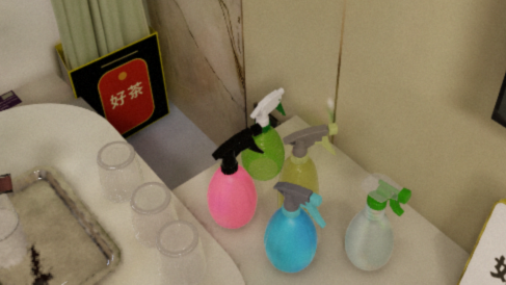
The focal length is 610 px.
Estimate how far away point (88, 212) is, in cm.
112.2
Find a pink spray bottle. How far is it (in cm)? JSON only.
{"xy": [229, 209], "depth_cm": 108.7}
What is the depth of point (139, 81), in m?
1.754
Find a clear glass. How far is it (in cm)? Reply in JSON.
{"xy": [124, 158], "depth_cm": 112.3}
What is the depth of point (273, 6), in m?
1.245
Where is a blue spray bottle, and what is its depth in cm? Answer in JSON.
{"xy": [281, 235], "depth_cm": 101.0}
